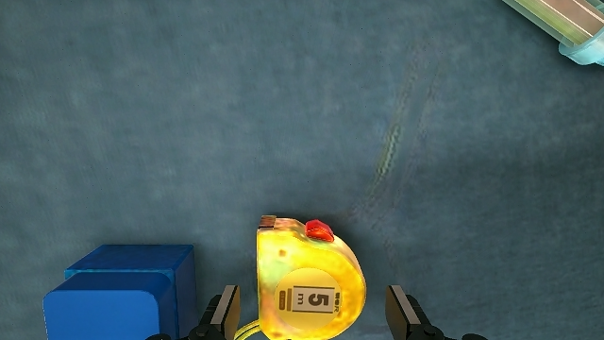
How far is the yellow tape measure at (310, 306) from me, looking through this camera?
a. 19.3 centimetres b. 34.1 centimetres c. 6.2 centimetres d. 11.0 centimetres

a. 19.3 centimetres

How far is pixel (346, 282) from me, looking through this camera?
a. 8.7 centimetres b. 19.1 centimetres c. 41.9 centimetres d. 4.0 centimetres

b. 19.1 centimetres

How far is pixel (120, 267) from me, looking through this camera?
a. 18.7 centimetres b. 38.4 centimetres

a. 18.7 centimetres

